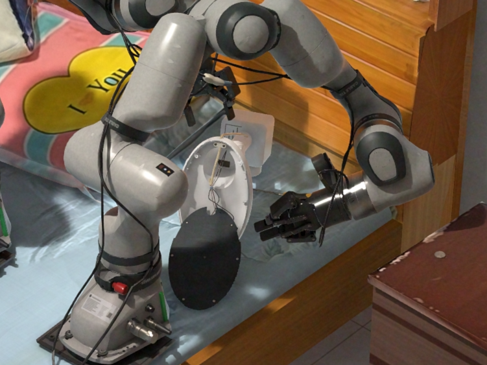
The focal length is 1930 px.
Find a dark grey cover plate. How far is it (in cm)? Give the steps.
Position in the image: (206, 267)
Endpoints: (169, 252), (239, 264)
Apparent size = √((239 − 169)² + (264 − 252)²) = 71 px
Real size ≈ 14.4 cm
Distance from the camera = focal length × real size ÷ apparent size = 1930 × 14.4 ÷ 71 = 391.4 cm
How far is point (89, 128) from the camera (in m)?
3.496
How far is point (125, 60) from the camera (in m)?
4.165
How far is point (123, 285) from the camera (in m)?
3.558
